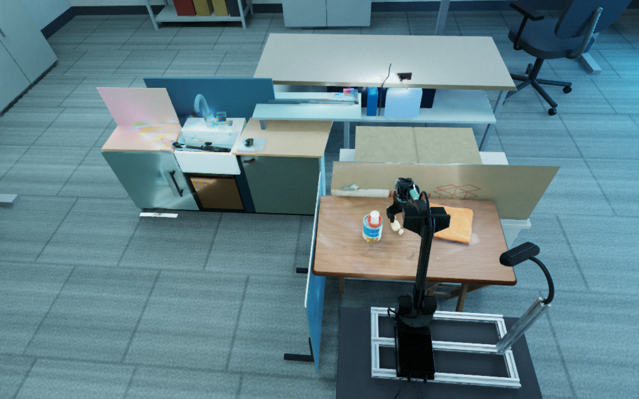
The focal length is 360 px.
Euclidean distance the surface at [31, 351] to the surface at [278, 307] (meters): 1.19
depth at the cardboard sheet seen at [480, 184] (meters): 1.28
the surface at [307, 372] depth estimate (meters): 1.63
